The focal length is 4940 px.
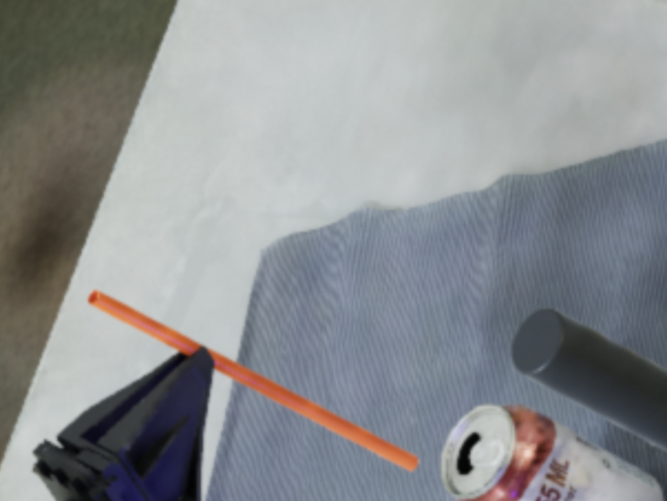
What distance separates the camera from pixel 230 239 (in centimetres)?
314.3

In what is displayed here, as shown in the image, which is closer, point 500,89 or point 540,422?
point 540,422

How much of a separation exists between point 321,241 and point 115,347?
0.638ft

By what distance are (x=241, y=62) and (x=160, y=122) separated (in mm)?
79

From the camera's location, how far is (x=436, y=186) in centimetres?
300.7

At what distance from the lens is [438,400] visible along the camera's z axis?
291.8cm

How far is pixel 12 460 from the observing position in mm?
3227

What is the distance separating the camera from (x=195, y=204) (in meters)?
3.19

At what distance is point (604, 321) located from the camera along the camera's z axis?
2.83 metres

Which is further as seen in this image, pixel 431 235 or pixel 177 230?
pixel 177 230

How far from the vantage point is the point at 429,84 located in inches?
120.17

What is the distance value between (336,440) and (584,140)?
9.39 inches

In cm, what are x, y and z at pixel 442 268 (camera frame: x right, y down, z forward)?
(6.6, 1.1, 296.5)

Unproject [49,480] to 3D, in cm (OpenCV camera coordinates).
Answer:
(-14.7, 11.9, 256.6)

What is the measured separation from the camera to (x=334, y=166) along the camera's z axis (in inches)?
121.73

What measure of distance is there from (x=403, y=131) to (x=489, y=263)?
157 millimetres

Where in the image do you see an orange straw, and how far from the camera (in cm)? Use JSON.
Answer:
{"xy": [369, 442], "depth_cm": 263.2}

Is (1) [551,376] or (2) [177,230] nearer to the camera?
(1) [551,376]
